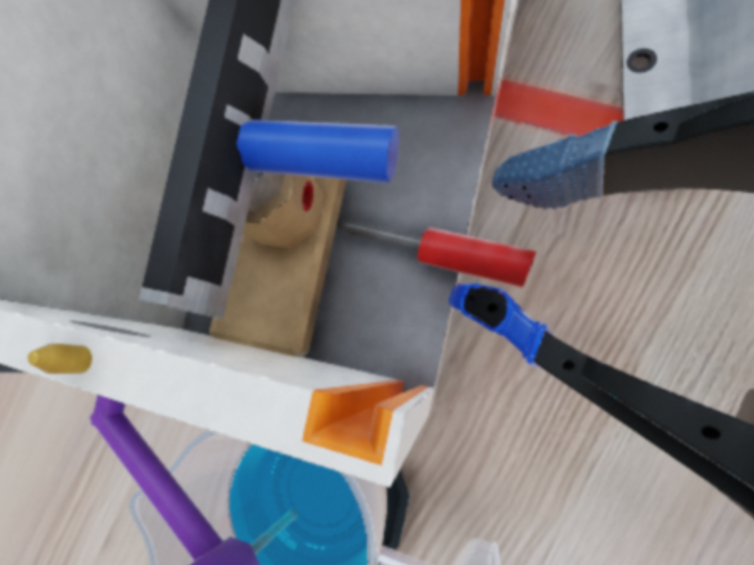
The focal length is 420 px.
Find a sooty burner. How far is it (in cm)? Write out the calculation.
Position in the image: (228, 64)
Endpoints: (181, 117), (395, 167)
Size in the image = √((395 - 181)² + (167 - 117)²) = 220 px
Real size ≈ 6.6 cm
Distance = focal length · real size / size in the image = 420 · 6.6 / 220 = 12.6 cm
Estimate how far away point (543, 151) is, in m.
0.121
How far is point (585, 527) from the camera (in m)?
0.202
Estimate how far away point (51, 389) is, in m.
0.311
